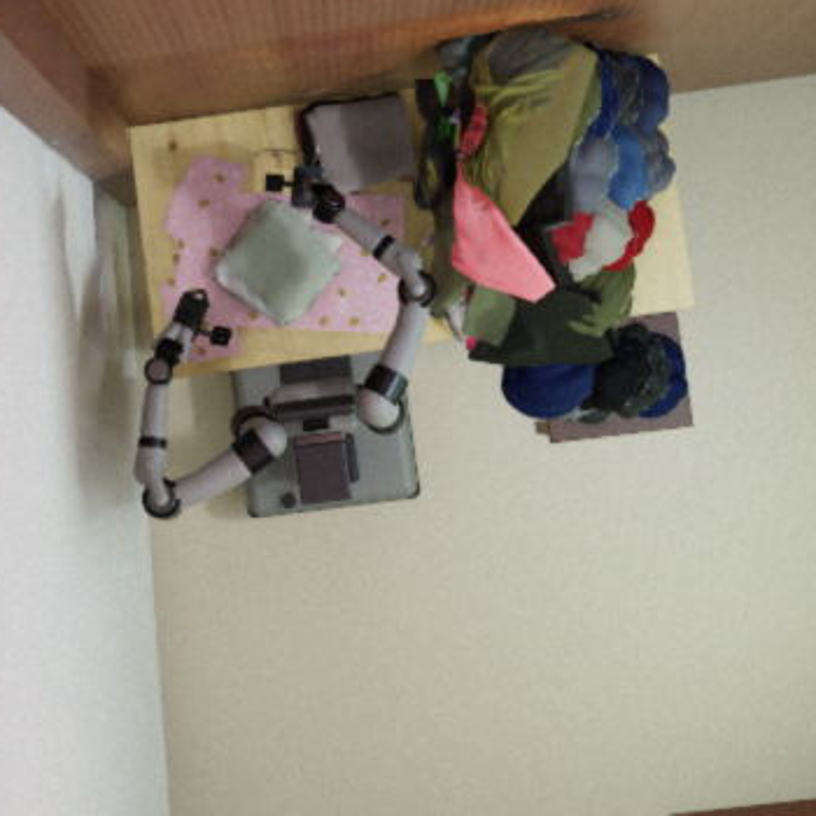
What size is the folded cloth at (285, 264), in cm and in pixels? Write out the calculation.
True size ≈ 23.4 cm
Edges: (249, 228), (317, 296)
Size in the image = √((317 − 249)² + (296 − 228)²) = 96 px
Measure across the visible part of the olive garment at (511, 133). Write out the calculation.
True size ≈ 41.1 cm
Edges: (491, 201), (545, 25)
Size in the image = √((545 − 491)² + (201 − 25)²) = 184 px
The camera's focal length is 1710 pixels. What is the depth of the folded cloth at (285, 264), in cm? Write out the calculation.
Distance from the camera = focal length × true size ÷ size in the image = 1710 × 23.4 ÷ 96 = 416.8 cm
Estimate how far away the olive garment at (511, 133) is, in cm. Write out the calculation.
Distance from the camera = focal length × true size ÷ size in the image = 1710 × 41.1 ÷ 184 = 382.0 cm
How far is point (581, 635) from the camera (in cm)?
483.0
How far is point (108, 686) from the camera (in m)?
3.951
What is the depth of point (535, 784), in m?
4.797
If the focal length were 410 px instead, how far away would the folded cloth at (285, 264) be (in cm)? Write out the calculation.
Distance from the camera = focal length × true size ÷ size in the image = 410 × 23.4 ÷ 96 = 99.9 cm
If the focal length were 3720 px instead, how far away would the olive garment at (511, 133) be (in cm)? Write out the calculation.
Distance from the camera = focal length × true size ÷ size in the image = 3720 × 41.1 ÷ 184 = 830.9 cm
